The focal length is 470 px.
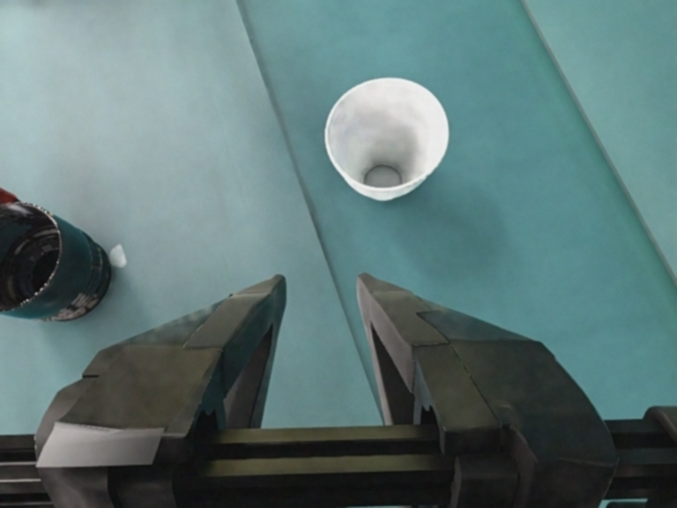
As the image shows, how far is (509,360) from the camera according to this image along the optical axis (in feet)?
0.29

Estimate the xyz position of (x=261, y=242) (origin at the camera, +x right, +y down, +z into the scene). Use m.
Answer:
(-0.060, -0.009, 0.362)

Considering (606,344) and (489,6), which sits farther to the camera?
(489,6)

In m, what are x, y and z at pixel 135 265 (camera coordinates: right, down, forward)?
(-0.158, 0.009, 0.364)

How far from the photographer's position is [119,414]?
0.258 ft

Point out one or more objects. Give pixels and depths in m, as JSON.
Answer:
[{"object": "black container", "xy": [38, 228], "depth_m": 0.346}, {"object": "white cup", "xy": [392, 145], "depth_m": 0.357}]

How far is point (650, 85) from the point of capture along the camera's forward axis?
1.052 ft

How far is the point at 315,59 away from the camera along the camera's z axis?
407mm

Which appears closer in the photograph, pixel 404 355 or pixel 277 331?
pixel 404 355

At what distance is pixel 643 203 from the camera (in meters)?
0.34

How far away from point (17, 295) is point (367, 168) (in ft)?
0.90

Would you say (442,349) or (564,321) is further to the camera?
(564,321)

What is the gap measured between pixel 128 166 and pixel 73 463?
359mm

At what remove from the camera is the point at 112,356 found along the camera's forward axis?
9.2 centimetres

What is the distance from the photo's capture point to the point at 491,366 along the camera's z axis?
0.09 metres

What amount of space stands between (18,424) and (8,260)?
11.8 cm

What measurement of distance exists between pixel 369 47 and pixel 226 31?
0.13m

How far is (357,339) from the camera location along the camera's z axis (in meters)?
0.34
